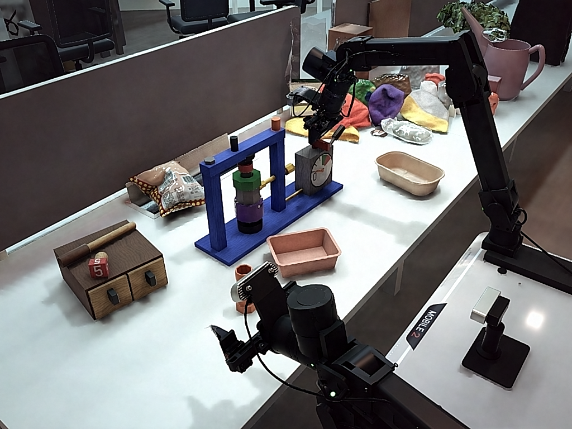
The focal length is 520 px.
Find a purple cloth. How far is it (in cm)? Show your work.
Pixel: (380, 107)
Edges: (373, 124), (394, 87)
Size in pixels = √((394 - 373)² + (124 - 87)²) = 43 px
True size ≈ 14.4 cm
Distance from the camera = focal length · true size / size in pixels = 520 · 14.4 / 43 = 174.1 cm
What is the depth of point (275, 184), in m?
1.22
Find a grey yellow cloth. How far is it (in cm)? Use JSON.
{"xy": [425, 113], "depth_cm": 170.2}
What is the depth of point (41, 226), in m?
1.19
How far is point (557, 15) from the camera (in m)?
2.05
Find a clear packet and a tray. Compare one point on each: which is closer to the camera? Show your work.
Clear packet: at (405, 133), depth ≈ 157.1 cm
Tray: at (302, 257), depth ≈ 113.1 cm
Depths: 113.1 < 157.1
Closer: tray
